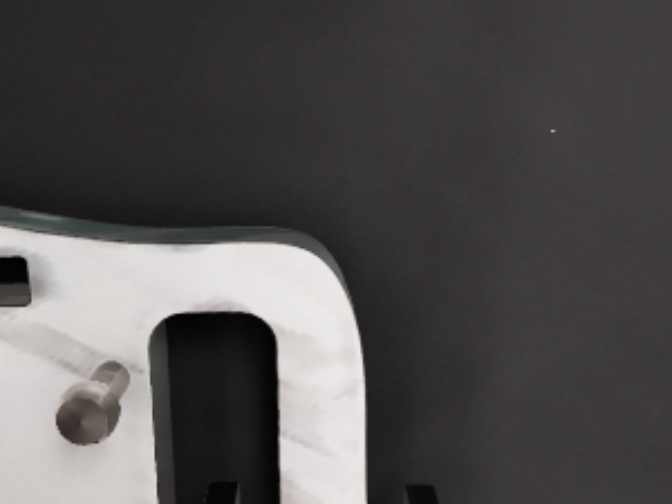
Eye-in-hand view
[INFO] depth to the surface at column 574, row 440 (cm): 19.3
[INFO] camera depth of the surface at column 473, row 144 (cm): 17.8
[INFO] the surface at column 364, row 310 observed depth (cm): 18.4
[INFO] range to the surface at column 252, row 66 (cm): 17.2
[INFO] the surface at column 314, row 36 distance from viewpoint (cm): 17.2
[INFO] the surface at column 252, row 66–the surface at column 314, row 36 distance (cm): 1.6
